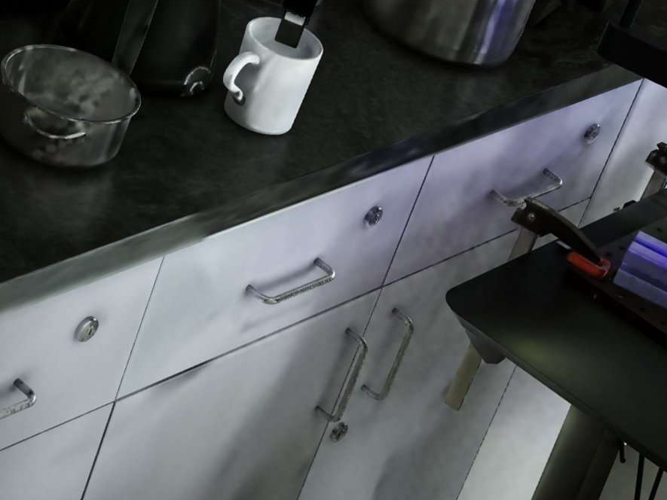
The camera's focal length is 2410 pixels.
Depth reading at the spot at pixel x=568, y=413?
2.57 m
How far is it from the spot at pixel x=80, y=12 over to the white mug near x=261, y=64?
0.17 m
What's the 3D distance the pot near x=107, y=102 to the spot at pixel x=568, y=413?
0.73 m
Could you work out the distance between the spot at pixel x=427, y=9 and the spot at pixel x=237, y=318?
0.39 m
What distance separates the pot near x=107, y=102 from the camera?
2.09 m
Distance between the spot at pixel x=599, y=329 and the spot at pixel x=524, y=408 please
0.65 m
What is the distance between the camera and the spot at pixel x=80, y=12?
2.17 m
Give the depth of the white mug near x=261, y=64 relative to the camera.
2.14 m
